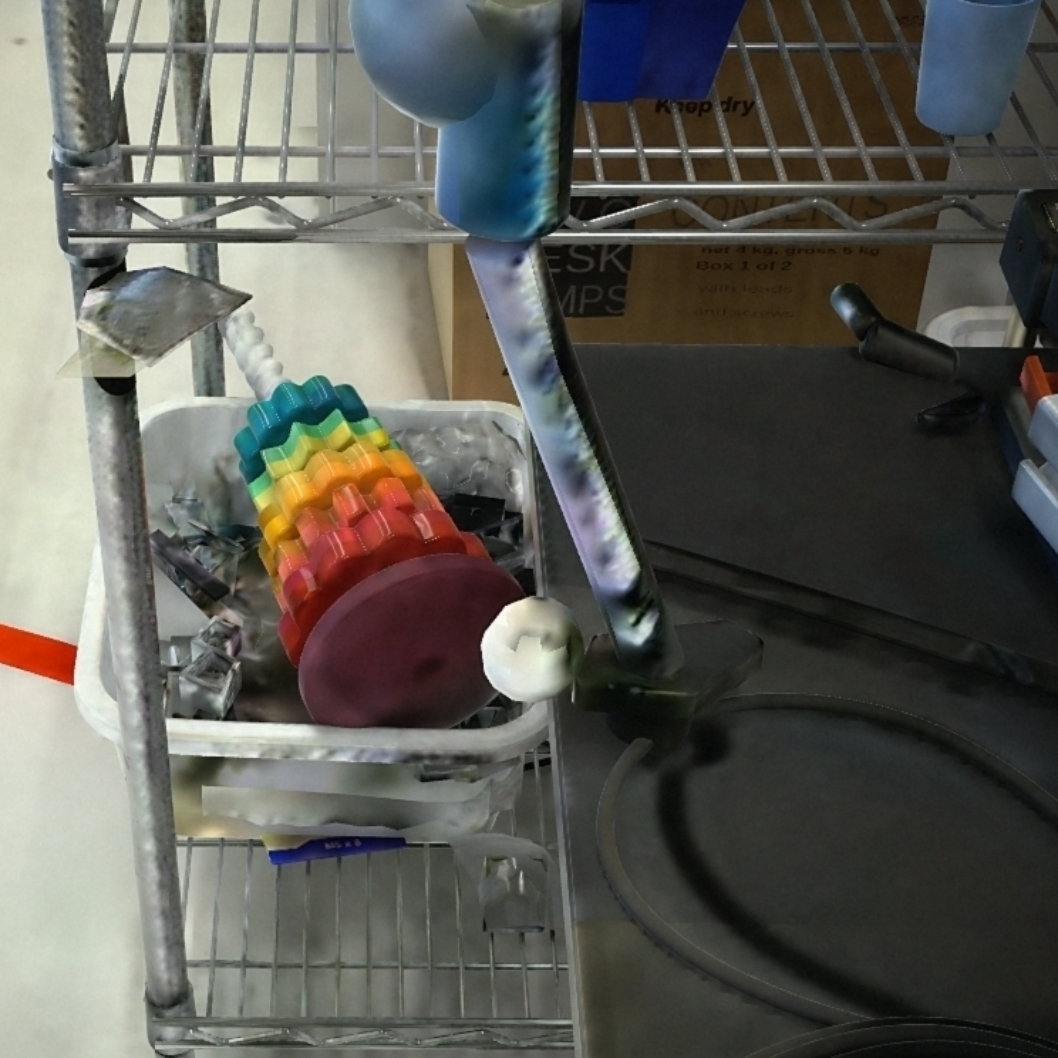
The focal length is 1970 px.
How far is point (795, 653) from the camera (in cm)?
58.0
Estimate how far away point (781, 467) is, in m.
0.648
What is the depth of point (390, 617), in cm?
118.2
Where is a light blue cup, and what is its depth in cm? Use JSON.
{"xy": [970, 87], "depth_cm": 87.6}
